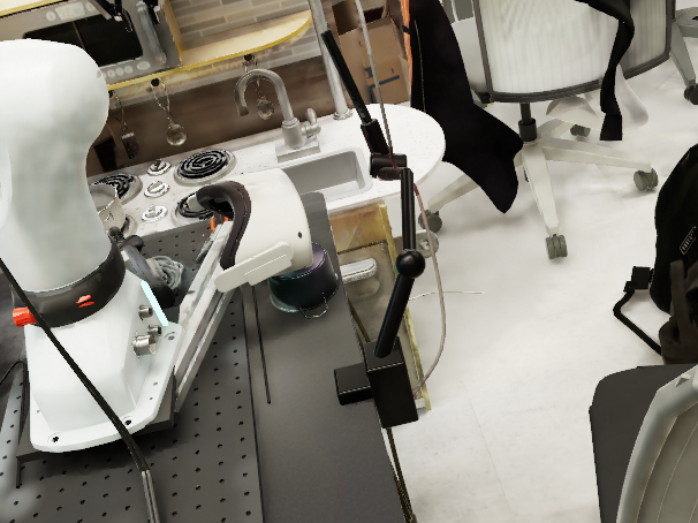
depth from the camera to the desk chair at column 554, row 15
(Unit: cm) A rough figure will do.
199
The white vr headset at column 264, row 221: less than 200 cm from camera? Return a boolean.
true
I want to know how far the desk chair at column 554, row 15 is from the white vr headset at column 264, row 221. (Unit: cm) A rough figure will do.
127
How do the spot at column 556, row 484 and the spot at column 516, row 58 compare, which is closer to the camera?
spot at column 556, row 484
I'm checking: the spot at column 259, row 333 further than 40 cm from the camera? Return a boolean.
true
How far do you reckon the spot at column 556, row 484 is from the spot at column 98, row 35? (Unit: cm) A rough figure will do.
121
